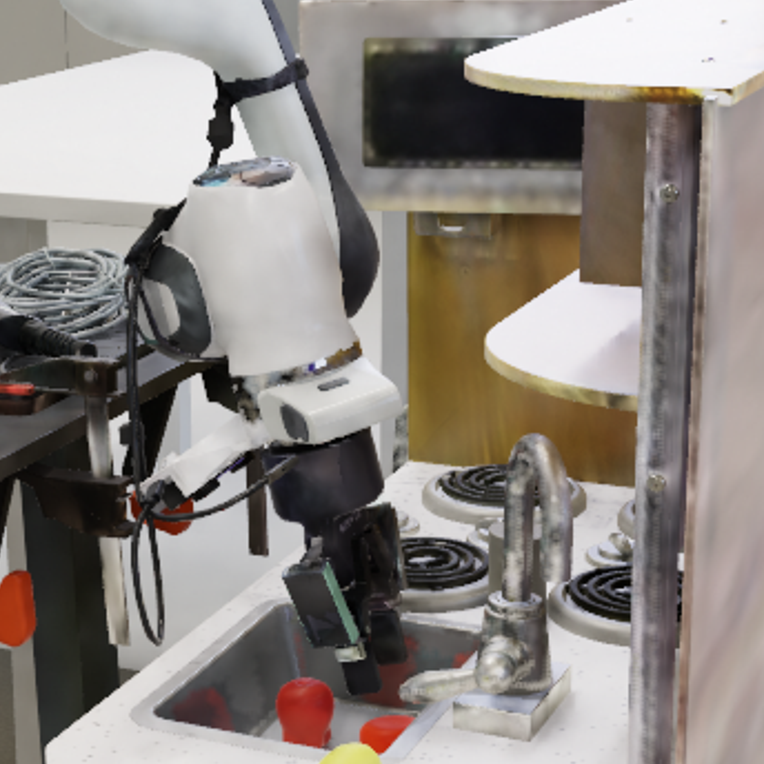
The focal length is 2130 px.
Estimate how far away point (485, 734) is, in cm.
133.5
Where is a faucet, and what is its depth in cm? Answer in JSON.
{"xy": [556, 527], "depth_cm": 124.3}
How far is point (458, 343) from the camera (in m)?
1.837
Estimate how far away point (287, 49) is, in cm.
144.6
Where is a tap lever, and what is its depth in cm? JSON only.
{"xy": [494, 678], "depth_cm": 130.8}
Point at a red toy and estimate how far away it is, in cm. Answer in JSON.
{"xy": [305, 727], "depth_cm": 145.5}
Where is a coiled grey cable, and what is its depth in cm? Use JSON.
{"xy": [74, 298], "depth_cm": 175.0}
